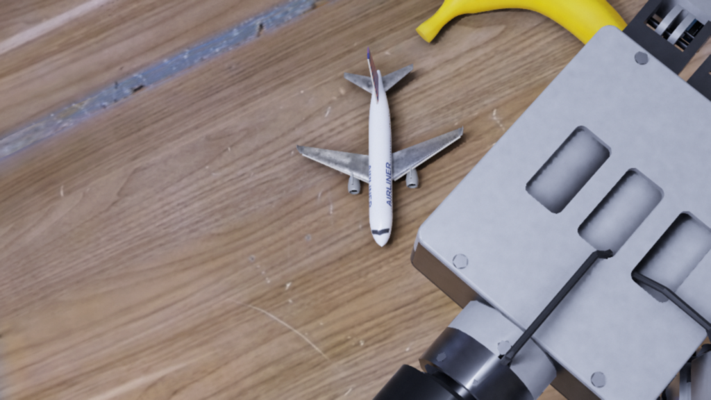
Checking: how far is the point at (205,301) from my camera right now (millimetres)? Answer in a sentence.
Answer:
The camera is 902 millimetres from the point at (205,301).
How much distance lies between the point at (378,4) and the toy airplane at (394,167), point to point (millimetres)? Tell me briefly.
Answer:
Around 154 millimetres, point to point.
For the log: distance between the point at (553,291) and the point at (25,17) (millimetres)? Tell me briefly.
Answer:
About 753 millimetres.
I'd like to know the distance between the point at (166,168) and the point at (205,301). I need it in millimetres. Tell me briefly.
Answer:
About 122 millimetres, straight-line.
